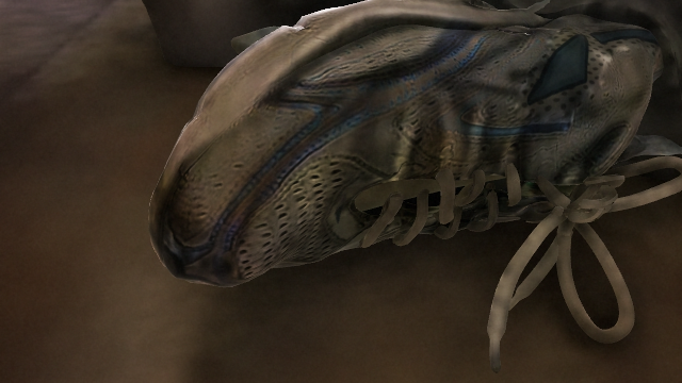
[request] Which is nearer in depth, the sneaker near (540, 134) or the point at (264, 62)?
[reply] The point at (264, 62).
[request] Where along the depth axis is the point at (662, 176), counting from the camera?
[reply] About 30.0 cm.
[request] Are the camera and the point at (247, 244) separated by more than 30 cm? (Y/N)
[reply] N.
